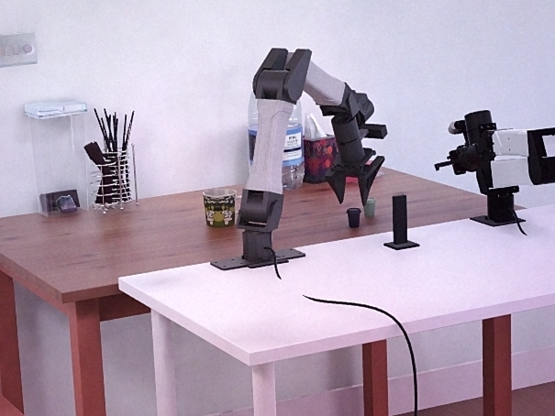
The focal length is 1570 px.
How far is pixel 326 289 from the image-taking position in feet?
10.172

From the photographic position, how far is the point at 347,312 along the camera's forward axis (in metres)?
2.941

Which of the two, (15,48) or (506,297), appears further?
(15,48)

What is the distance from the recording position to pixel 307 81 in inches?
133.74

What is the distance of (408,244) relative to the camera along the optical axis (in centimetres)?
340.0

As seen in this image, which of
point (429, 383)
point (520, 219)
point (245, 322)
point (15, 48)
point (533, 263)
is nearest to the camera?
point (245, 322)

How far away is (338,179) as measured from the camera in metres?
3.652

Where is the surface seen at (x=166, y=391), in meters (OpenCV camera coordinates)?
(-0.229, 0.380, 3.243)

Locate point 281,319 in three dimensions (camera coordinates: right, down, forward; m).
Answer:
(0.007, 0.206, 2.912)

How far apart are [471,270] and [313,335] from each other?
517 millimetres

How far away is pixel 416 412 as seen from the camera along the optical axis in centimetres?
284.8

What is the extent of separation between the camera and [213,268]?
3286 millimetres

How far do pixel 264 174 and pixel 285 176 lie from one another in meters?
0.777

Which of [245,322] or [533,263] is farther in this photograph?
[533,263]

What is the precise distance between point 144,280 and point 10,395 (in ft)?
2.728

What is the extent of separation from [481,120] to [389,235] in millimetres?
356

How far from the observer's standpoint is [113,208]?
3.907m

